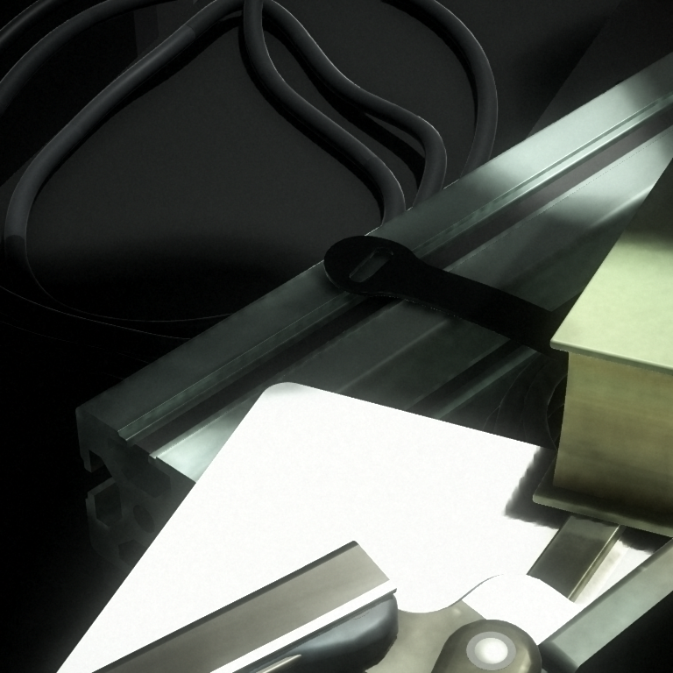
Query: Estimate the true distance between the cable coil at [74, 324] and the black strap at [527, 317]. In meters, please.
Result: about 0.126 m
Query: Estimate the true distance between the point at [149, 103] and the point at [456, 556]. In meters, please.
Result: about 0.280 m
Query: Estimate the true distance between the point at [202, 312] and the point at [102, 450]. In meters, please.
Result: about 0.116 m
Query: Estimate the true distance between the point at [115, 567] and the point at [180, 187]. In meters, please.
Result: about 0.164 m
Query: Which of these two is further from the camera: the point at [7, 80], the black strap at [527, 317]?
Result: the point at [7, 80]
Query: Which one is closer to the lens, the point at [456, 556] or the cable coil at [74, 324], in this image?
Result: the point at [456, 556]
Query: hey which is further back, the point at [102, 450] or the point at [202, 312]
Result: the point at [202, 312]
